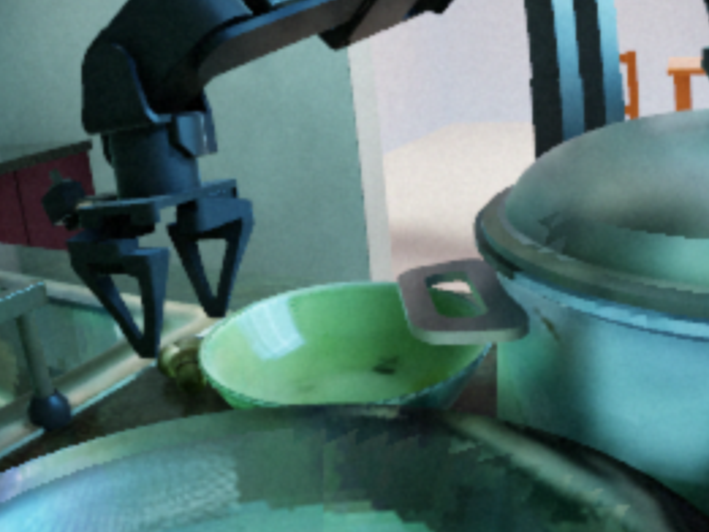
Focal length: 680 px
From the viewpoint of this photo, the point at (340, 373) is 45.1 cm away.
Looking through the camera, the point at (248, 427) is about 22.5 cm away.
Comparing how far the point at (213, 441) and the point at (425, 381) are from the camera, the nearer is the point at (213, 441).
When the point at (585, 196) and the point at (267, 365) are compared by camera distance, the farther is the point at (267, 365).
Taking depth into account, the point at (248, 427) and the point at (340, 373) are 22.8 cm apart.
